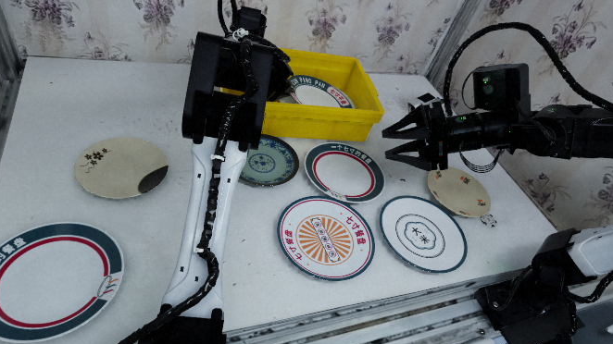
which is nearer, point [78, 310] or the beige plate at [442, 183] -> Point [78, 310].
which is nearer, point [265, 135] or point [609, 104] -> Point [609, 104].
which is nearer, the white plate at [425, 248] or point [253, 71] -> Point [253, 71].
which is nearer, the light yellow plate at [137, 160] or point [529, 221] -> The light yellow plate at [137, 160].
